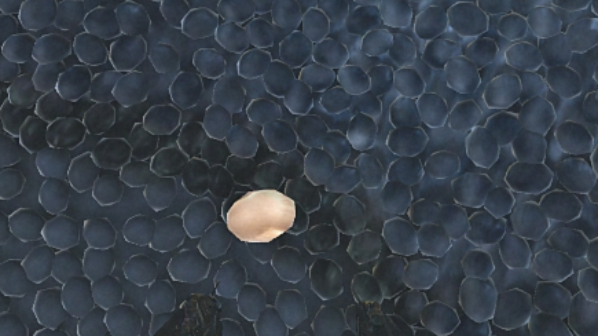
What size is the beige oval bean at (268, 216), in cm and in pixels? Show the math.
Real size ~ 1.5 cm
Edges: (226, 216), (295, 216)
Apparent size = 295 - 226 = 69 px
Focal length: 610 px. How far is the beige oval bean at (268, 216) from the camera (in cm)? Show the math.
Distance from the camera = focal length * real size / apparent size = 610 * 1.5 / 69 = 13.3 cm
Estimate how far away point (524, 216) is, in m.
0.133
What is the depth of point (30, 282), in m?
0.142
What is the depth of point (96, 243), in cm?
14.1
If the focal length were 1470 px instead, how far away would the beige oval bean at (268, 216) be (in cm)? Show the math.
Distance from the camera = focal length * real size / apparent size = 1470 * 1.5 / 69 = 32.0 cm
